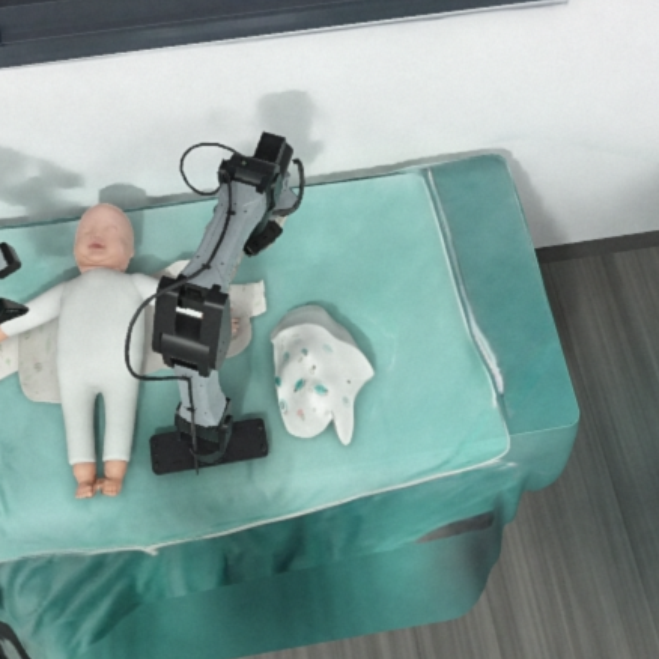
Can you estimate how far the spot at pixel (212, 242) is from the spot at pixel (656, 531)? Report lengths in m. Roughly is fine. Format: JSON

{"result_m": 1.5}

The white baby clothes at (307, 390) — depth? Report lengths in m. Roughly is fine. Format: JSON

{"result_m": 1.5}

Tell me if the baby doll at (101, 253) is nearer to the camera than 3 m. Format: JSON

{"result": true}

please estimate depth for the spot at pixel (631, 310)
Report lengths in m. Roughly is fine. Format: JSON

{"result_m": 2.3}

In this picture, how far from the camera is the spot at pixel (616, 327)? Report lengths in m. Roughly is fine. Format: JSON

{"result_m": 2.3}

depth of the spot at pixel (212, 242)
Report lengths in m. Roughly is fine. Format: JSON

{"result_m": 1.1}

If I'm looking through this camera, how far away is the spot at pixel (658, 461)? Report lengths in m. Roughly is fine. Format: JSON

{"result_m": 2.2}

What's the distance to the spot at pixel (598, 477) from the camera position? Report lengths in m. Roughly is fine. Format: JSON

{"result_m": 2.2}

